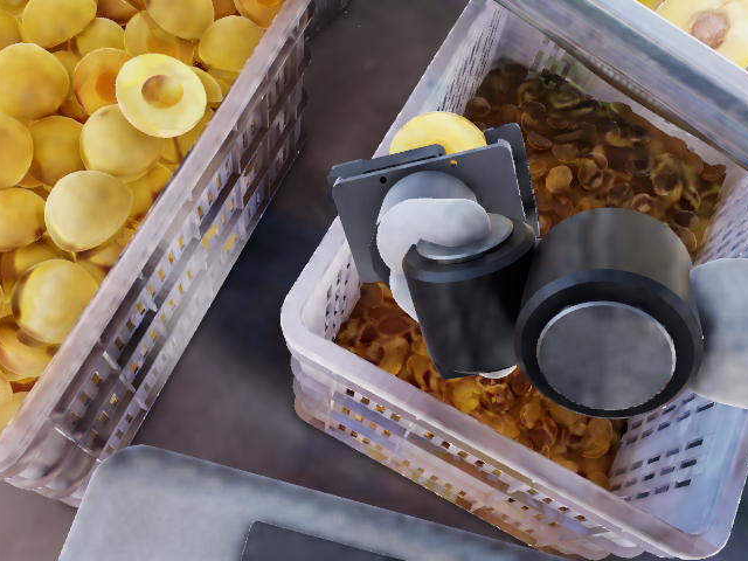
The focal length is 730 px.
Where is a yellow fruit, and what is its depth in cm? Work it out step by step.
Position in the image: (177, 89)
Opposite edges: (126, 62), (192, 127)
Span in the image = sqrt((192 - 126)^2 + (127 - 62)^2) = 93 px
Physical span: about 7.2 cm
Depth = focal length * physical span / span in the image = 730 * 7.2 / 93 = 56.5 cm
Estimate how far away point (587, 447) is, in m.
0.756
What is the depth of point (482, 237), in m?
0.300
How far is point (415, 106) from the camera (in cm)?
62.7
